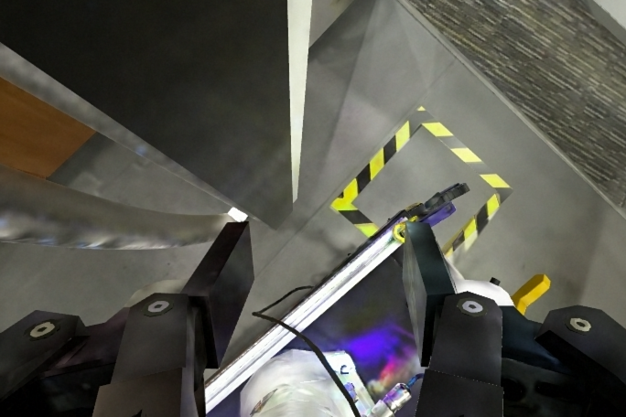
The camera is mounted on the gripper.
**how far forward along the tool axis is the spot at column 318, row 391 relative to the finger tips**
Approximately 23.0cm

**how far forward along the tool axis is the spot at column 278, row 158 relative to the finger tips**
Approximately 30.3cm

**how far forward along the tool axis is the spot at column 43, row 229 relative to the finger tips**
Approximately 3.0cm

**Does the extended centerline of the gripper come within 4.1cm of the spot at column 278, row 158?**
No

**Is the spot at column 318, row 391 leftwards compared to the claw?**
Yes

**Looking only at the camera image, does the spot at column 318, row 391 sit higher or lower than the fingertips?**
Lower

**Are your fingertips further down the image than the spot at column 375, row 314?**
No

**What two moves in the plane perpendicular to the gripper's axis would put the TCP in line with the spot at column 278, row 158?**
6.7cm left, 7.1cm down

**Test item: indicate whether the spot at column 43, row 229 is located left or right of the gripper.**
Left

